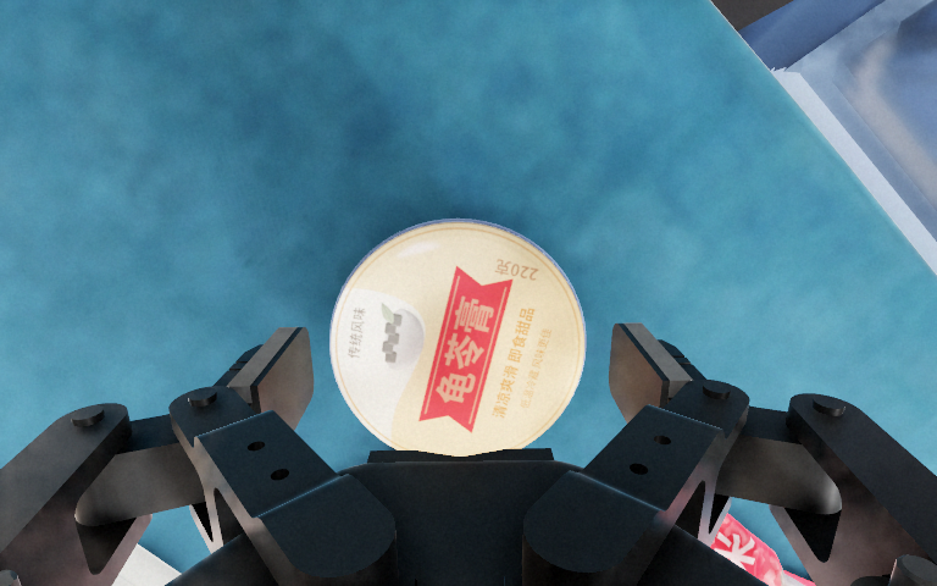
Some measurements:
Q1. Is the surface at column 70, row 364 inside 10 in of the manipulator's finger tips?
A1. Yes.

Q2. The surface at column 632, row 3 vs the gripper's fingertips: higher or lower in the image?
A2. Higher.

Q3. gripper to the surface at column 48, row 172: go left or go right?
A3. Left.

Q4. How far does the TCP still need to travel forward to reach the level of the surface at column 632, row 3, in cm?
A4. 6.2 cm.

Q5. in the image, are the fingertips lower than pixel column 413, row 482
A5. No.

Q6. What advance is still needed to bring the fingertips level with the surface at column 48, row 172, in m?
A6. 0.056 m.

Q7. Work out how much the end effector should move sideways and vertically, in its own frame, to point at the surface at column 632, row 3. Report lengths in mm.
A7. 60 mm right / 103 mm up.

